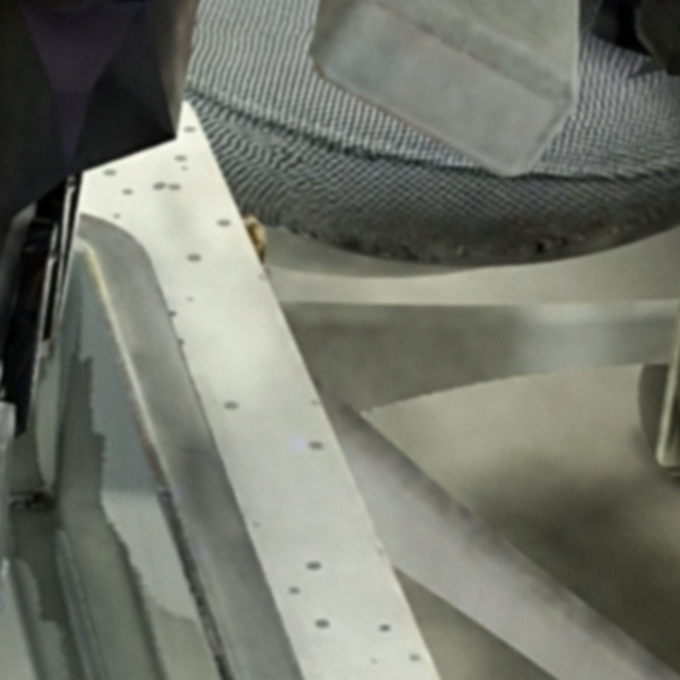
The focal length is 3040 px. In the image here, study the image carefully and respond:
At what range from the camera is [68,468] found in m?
0.708

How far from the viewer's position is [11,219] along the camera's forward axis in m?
0.531

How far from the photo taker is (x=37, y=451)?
2.357 ft

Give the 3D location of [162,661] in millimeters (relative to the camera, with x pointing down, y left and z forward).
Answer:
(65, 36, 610)

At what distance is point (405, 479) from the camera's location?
1337mm

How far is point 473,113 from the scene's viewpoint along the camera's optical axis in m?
0.485

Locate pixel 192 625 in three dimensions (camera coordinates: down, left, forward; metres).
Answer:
(0.055, 0.028, 0.583)

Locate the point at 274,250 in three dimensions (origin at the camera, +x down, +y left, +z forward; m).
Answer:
(-0.032, 0.024, 1.089)

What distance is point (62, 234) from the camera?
0.584 m

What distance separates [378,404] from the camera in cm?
144.7

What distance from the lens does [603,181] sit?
1.006m

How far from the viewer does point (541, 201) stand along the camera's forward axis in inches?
39.22

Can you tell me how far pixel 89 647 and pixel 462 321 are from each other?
801 mm

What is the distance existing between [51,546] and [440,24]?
0.264 m
